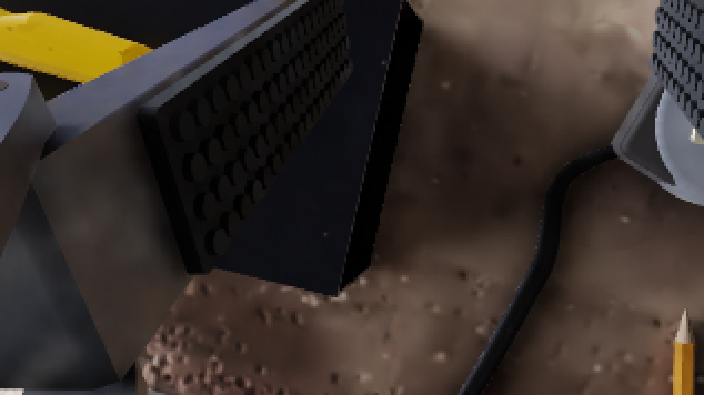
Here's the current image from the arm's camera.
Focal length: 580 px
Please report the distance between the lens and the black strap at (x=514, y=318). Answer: Approximately 208 millimeters.
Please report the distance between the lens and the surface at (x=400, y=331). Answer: Approximately 226 millimeters.
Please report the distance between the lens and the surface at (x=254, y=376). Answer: Approximately 243 millimeters.
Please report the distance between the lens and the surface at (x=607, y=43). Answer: Approximately 195 millimeters.
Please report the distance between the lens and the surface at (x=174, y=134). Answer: Approximately 64 millimeters.
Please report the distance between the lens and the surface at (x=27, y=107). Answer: Approximately 49 millimeters.
